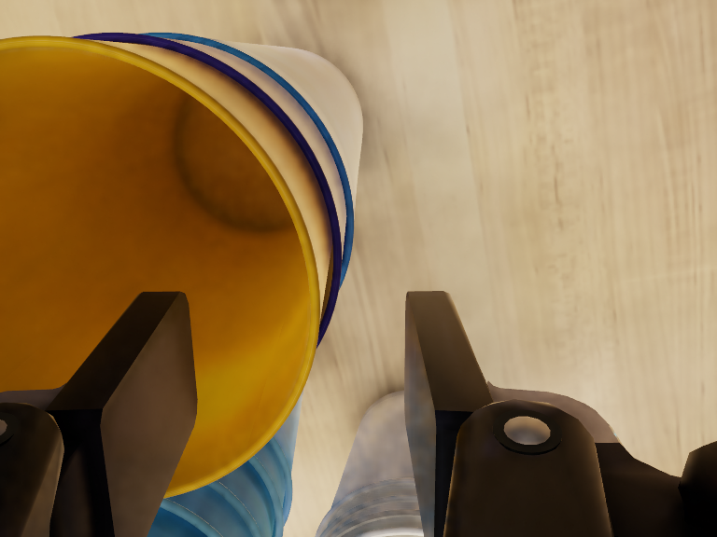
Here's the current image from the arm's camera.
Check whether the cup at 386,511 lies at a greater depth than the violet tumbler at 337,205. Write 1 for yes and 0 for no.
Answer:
1
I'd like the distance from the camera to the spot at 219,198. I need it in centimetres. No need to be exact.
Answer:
Approx. 28 centimetres
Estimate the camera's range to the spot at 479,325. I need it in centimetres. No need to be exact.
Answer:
Approx. 35 centimetres
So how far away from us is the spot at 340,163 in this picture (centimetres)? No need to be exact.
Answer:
Approx. 17 centimetres
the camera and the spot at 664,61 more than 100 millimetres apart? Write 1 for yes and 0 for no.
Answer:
1
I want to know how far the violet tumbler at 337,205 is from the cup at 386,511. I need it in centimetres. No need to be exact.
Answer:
Approx. 14 centimetres
